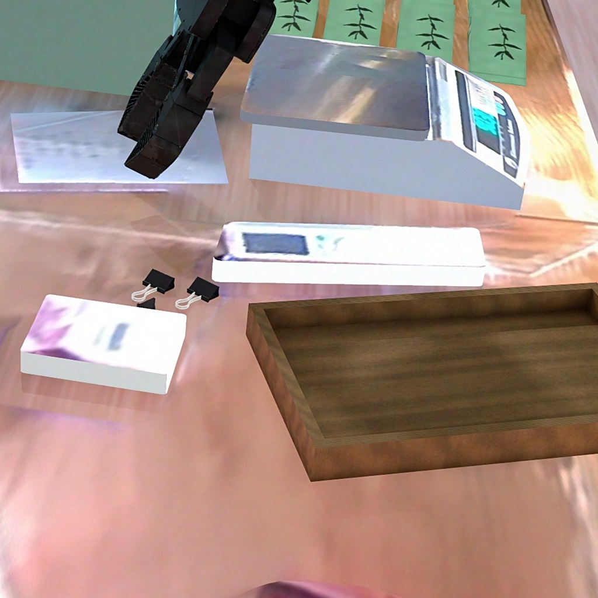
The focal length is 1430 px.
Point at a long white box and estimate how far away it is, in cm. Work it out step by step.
Pixel: (346, 243)
Opposite edges: (215, 251), (484, 256)
Apparent size = √((484 - 215)² + (256 - 251)²) = 269 px
True size ≈ 20.1 cm
Depth = focal length × true size / apparent size = 1430 × 20.1 / 269 = 106.9 cm
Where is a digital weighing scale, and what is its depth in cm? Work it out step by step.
Pixel: (383, 91)
Opposite edges: (249, 77), (427, 96)
Apparent size = √((427 - 249)² + (96 - 77)²) = 179 px
True size ≈ 15.1 cm
Depth = focal length × true size / apparent size = 1430 × 15.1 / 179 = 120.6 cm
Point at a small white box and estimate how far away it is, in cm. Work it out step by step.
Pixel: (83, 326)
Opposite edges: (29, 332), (178, 355)
Apparent size = √((178 - 29)² + (355 - 332)²) = 151 px
True size ≈ 9.7 cm
Depth = focal length × true size / apparent size = 1430 × 9.7 / 151 = 91.9 cm
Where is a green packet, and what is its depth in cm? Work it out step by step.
Pixel: (484, 35)
Opposite edges: (467, 47), (526, 47)
Apparent size = 526 - 467 = 59 px
True size ≈ 6.0 cm
Depth = focal length × true size / apparent size = 1430 × 6.0 / 59 = 145.4 cm
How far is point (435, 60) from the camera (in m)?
1.297
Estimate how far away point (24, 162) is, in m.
1.152
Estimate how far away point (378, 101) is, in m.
1.181
